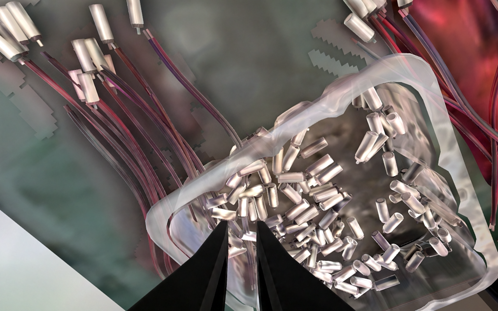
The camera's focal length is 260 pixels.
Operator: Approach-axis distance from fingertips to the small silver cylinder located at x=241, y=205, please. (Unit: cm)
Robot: 1.8 cm
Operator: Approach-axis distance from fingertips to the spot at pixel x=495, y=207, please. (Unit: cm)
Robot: 2.3 cm
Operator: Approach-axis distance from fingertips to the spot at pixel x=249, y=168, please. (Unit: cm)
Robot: 1.7 cm
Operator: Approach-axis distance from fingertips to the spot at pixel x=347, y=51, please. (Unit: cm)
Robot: 3.6 cm
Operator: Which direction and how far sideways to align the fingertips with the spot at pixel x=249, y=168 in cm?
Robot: right 0.4 cm
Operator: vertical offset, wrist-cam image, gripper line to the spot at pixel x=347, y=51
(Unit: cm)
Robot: up 7.3 cm
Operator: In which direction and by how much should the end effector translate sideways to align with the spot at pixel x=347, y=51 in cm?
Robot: right 4.9 cm
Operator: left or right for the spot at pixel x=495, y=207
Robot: right
